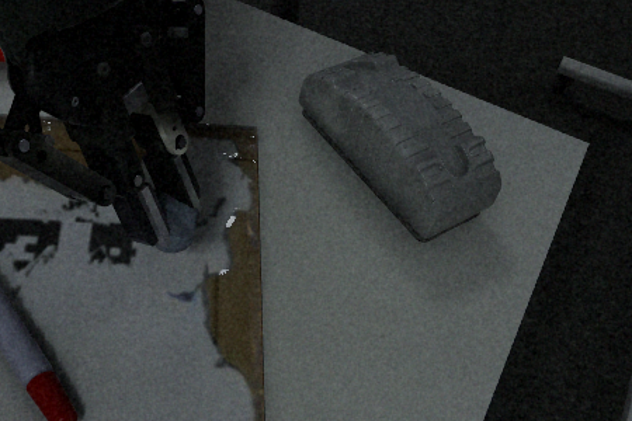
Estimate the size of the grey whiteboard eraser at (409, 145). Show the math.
Real size ≈ 13.4 cm
Endpoints: (336, 64), (475, 217)
Apparent size = sqrt((475 - 336)^2 + (217 - 64)^2) = 207 px
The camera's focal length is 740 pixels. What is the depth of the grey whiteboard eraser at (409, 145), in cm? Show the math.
Distance from the camera = focal length * real size / apparent size = 740 * 13.4 / 207 = 47.9 cm
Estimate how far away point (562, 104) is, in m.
1.683
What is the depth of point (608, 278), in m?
1.385
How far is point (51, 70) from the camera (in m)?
0.301
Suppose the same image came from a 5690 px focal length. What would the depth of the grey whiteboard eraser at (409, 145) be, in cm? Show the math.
Distance from the camera = focal length * real size / apparent size = 5690 * 13.4 / 207 = 368.3 cm
